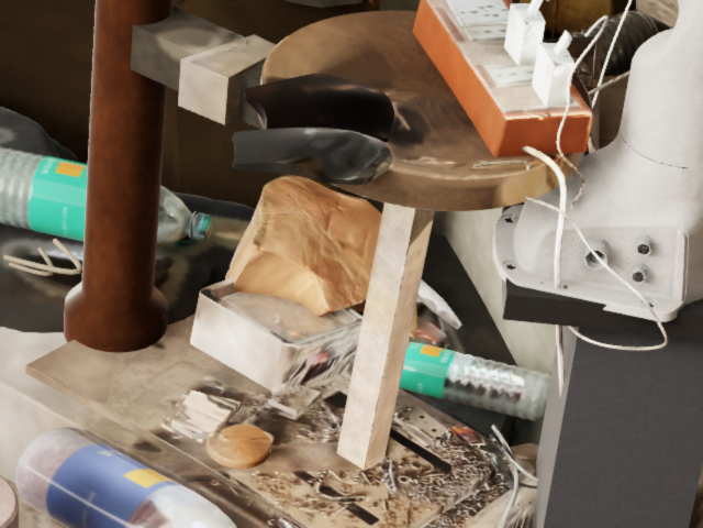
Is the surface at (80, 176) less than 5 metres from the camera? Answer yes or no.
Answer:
yes
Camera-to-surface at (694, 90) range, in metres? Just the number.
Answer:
2.28
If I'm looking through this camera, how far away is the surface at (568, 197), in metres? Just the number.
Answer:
2.38
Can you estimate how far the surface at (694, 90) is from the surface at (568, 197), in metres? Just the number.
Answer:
0.17
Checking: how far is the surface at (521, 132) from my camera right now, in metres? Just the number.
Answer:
2.29
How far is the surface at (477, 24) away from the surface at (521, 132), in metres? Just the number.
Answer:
0.16
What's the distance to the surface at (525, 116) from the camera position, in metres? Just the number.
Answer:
2.28
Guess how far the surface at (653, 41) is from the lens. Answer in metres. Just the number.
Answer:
2.32
